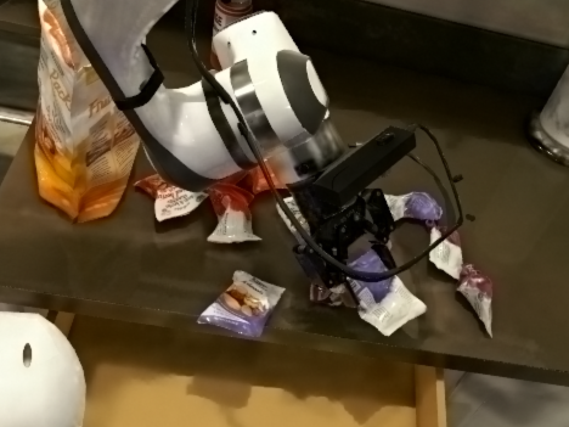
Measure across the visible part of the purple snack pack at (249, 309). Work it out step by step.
Real span ≈ 6.5 cm
Edges: (221, 294), (267, 319)
Span in pixels = √((267 - 221)² + (319 - 294)²) = 52 px
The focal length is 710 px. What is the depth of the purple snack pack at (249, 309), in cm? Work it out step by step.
Distance = focal length × real span / span in pixels = 710 × 6.5 / 52 = 88.8 cm
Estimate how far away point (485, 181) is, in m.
1.20
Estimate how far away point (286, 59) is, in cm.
67.5
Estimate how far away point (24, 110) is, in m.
1.30
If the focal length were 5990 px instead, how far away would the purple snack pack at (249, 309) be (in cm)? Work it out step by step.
Distance = focal length × real span / span in pixels = 5990 × 6.5 / 52 = 748.8 cm
